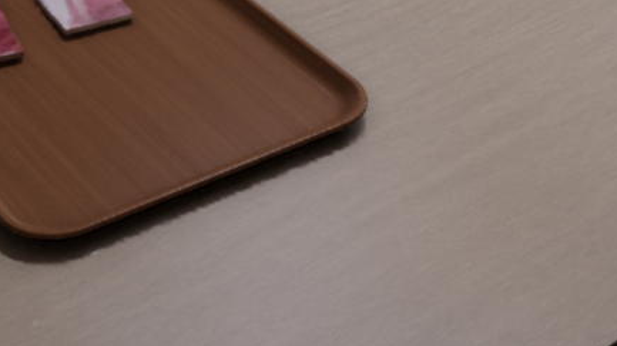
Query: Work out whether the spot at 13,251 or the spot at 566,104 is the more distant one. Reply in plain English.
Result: Between the spot at 13,251 and the spot at 566,104, the one lying at greater depth is the spot at 566,104.
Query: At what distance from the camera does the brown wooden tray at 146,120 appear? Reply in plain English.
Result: The brown wooden tray at 146,120 lies at roughly 93.3 cm from the camera.
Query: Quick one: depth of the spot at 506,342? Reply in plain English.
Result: The spot at 506,342 is at a depth of 78.8 cm.
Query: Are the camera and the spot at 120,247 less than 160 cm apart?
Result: Yes
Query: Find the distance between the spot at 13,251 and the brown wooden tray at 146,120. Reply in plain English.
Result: The estimated distance from the brown wooden tray at 146,120 to the spot at 13,251 is 14.7 cm.
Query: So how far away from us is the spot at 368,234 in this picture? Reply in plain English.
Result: Along the camera's viewing axis, the spot at 368,234 is 85.6 cm out.
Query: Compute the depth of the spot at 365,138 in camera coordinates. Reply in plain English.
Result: The photo places the spot at 365,138 at a depth of 93.4 cm.
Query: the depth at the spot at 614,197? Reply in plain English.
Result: The distance from the camera to the spot at 614,197 is 89.5 cm.
